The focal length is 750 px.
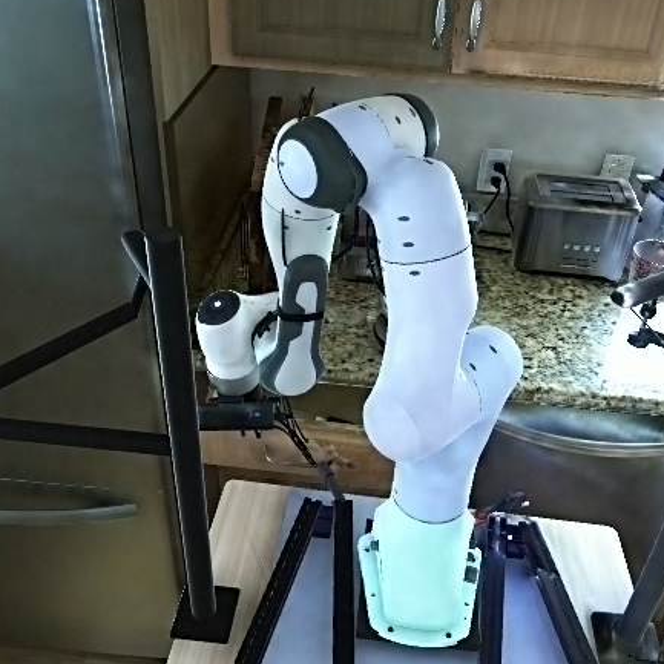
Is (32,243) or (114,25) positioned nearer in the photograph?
(114,25)

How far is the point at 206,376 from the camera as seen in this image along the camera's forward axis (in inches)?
60.96

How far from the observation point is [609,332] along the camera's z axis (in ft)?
5.201

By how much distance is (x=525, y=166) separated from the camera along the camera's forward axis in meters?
1.828

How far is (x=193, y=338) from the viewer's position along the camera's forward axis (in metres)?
1.467

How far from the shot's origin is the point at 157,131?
123.8cm

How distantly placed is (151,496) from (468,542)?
0.700m

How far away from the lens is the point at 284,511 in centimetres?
127.3

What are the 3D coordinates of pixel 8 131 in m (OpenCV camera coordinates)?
(-0.457, -0.284, 1.064)

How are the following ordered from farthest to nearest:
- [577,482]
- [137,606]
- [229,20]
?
[137,606] > [577,482] > [229,20]

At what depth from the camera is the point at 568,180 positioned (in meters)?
1.760

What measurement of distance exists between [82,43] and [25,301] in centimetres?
45.2

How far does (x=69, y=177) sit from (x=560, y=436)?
1.009m

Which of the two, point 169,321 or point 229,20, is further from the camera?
point 229,20

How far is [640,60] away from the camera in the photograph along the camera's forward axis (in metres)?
1.349

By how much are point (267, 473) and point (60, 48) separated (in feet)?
3.257

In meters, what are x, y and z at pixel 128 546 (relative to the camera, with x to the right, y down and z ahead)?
(-0.432, 0.456, 1.603)

